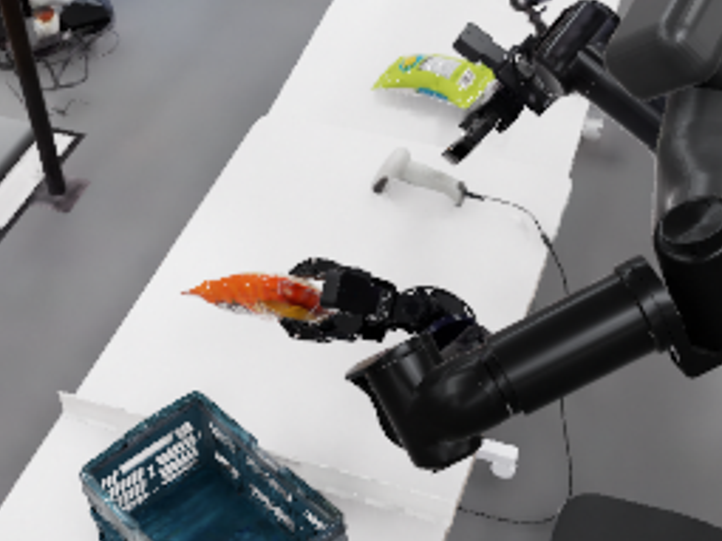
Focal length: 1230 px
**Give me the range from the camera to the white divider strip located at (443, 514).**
1.68 m

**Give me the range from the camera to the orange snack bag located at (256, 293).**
1.65 m

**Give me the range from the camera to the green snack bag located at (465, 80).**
2.36 m

